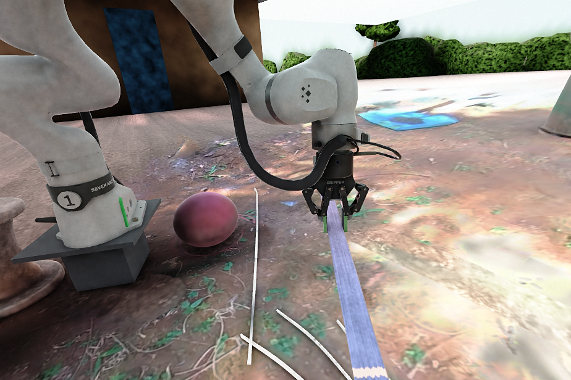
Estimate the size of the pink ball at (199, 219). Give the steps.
Real size ≈ 18.7 cm
Endpoints: (173, 219), (237, 219)
Size in pixels = 237 − 173 = 64 px
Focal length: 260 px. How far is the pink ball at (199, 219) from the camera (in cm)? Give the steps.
Depth = focal length × real size / size in pixels = 260 × 18.7 / 64 = 76.0 cm
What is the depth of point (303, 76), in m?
0.408
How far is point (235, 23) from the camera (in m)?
0.447
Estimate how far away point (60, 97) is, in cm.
49.7
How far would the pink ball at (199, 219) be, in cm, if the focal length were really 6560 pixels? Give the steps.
Depth = focal length × real size / size in pixels = 6560 × 18.7 / 64 = 1916.8 cm
